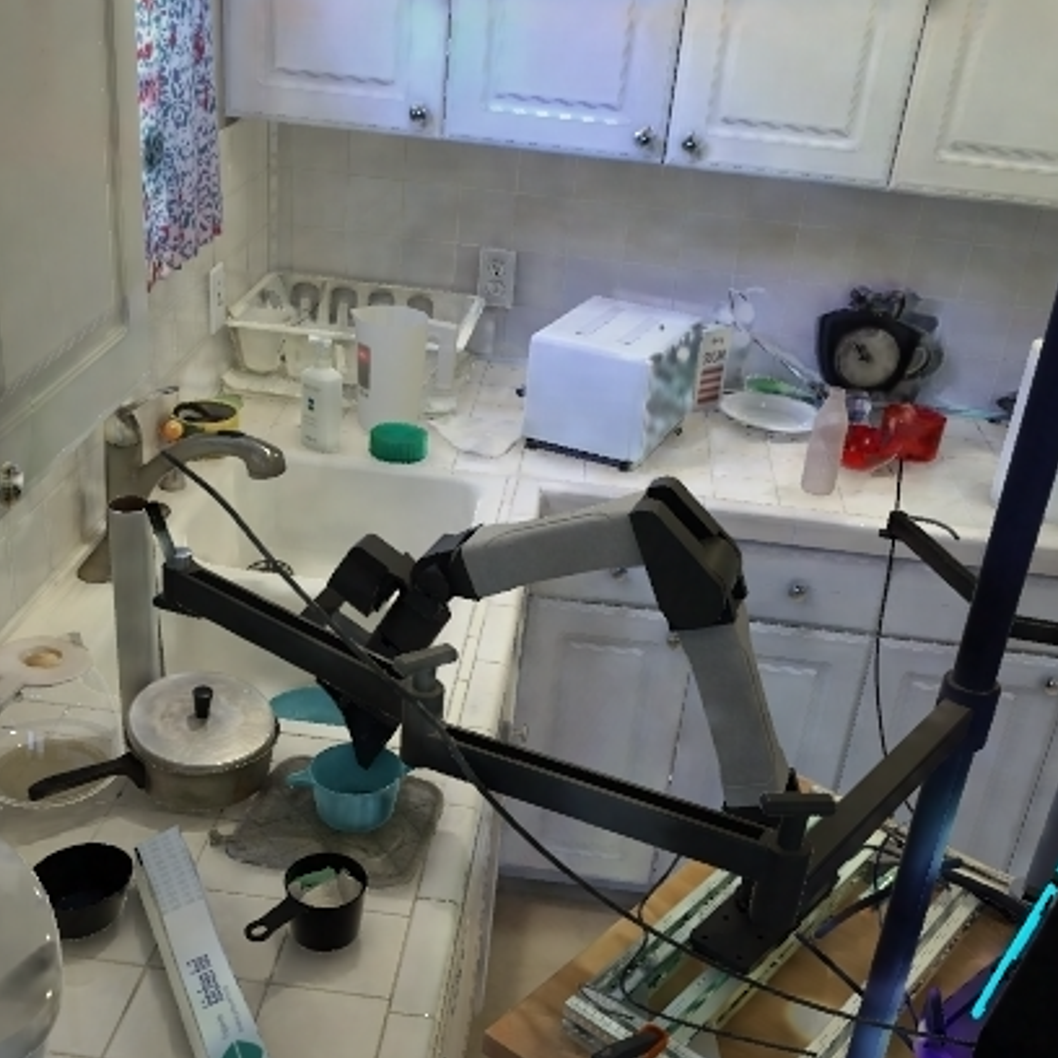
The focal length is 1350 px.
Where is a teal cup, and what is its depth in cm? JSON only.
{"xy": [333, 768], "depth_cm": 145.0}
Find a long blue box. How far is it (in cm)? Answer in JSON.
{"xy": [206, 958], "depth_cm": 117.3}
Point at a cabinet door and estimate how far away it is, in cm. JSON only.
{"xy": [16, 304], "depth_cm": 90.0}
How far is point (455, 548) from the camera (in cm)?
130.8
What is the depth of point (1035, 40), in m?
2.18
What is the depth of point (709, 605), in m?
1.22
